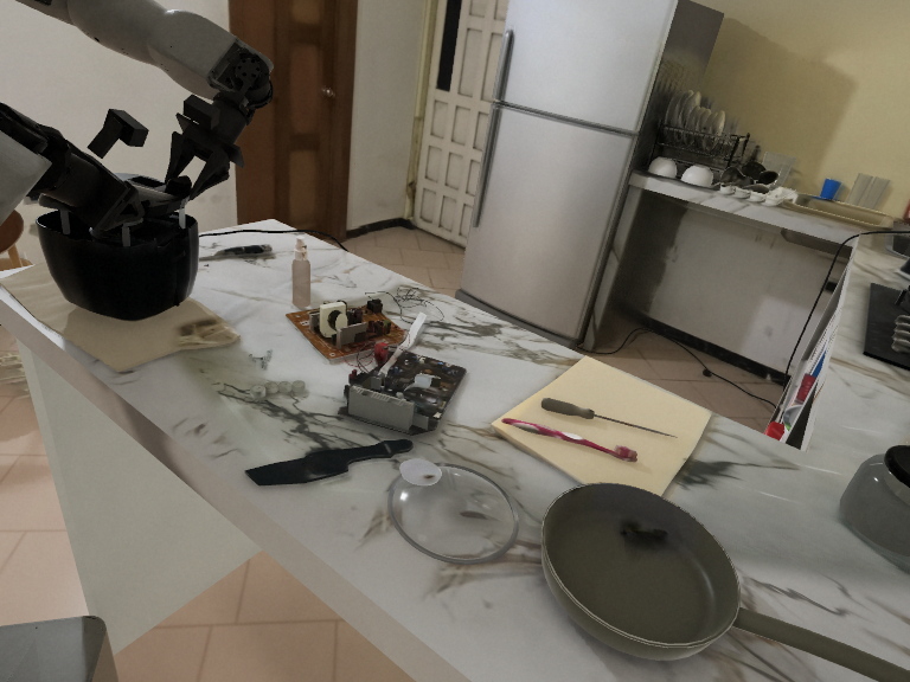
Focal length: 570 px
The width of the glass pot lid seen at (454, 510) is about 0.152 m.
